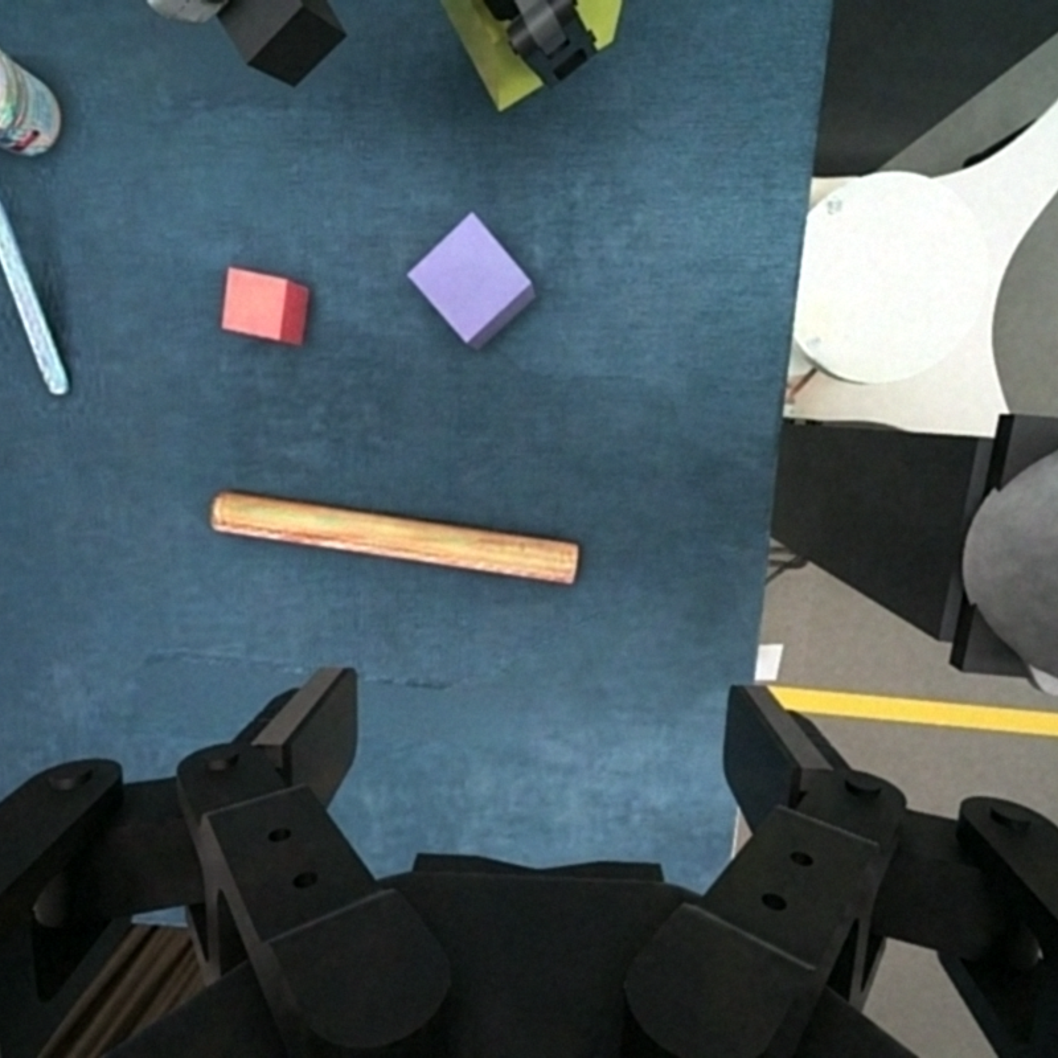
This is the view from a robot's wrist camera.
Edge to edge, the purple cube seen at (460, 269) spans 50 mm.
In camera coordinates, the pinkish-red cube seen at (278, 304) has a depth of 395 mm.
The wooden stick seen at (478, 549) and the lidded jar seen at (42, 124) are 365 mm apart.
